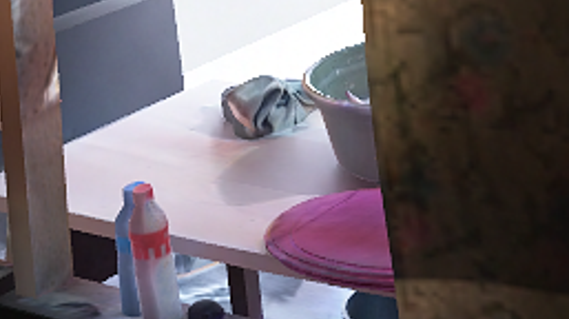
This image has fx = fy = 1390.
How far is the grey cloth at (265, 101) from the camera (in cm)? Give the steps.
Actual size ≈ 12.0 cm
Opposite edges: (256, 76), (276, 131)
Size in pixels = √((276 − 256)² + (131 − 76)²) = 59 px
Distance = focal length × actual size / size in pixels = 1390 × 12.0 / 59 = 282.7 cm
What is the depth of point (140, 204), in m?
2.131
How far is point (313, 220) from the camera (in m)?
2.335
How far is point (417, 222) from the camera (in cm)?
197.3
